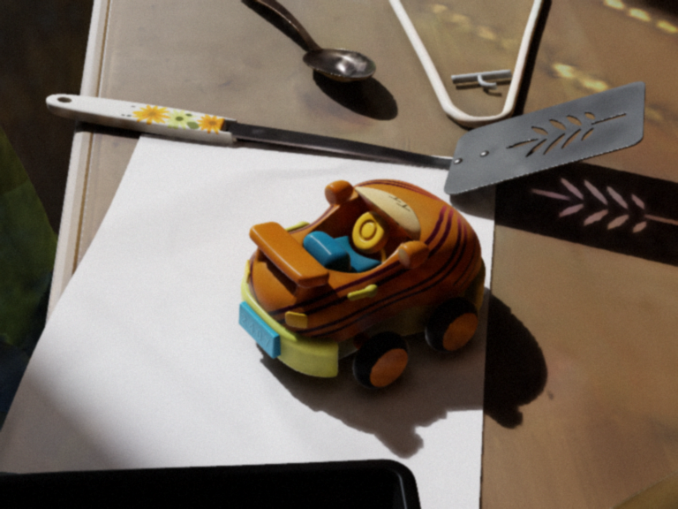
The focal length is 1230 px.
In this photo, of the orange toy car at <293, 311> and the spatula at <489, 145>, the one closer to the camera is the orange toy car.
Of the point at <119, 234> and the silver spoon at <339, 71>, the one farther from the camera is the silver spoon at <339, 71>.
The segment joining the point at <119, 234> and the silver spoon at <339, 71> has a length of 0.214 m.
